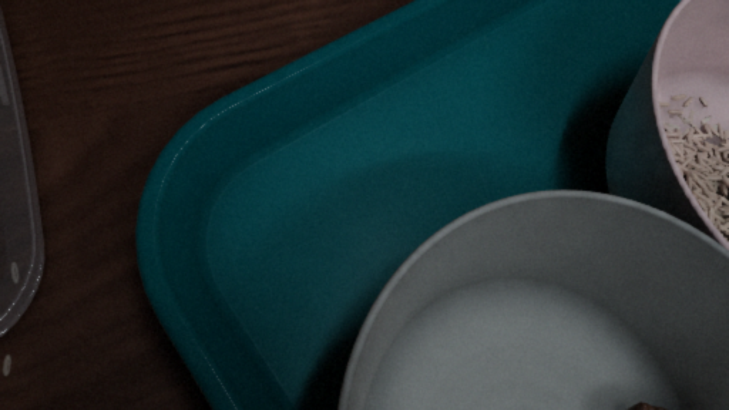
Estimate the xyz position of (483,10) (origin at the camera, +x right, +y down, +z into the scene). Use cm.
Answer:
(4.3, -7.0, 22.4)

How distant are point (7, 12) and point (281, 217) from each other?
11.4 cm

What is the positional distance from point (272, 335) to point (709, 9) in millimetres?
172

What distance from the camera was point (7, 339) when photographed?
6.56 inches

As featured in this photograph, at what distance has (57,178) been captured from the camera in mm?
185

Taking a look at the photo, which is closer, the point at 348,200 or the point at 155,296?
the point at 155,296

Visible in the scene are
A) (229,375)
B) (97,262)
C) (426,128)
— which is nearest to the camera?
(229,375)

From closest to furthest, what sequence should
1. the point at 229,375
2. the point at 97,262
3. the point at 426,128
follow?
the point at 229,375, the point at 97,262, the point at 426,128

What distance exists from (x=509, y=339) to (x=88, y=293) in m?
0.121

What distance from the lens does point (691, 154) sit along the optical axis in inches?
8.46

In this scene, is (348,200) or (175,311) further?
(348,200)

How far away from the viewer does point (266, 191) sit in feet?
0.622

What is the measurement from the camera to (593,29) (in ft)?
0.785

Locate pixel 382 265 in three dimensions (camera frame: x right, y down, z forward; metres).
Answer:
(0.005, 0.018, 0.187)

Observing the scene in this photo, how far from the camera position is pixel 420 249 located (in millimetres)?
137

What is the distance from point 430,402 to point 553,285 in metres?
0.050

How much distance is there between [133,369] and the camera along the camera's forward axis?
169mm

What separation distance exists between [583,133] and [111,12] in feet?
0.551

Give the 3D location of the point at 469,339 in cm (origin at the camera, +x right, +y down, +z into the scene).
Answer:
(3.0, 3.9, 18.0)

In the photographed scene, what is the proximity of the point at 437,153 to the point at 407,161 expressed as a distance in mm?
11

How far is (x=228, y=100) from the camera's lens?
0.182 meters

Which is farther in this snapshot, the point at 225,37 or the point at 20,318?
the point at 225,37

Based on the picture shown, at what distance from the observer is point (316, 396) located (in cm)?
17.0
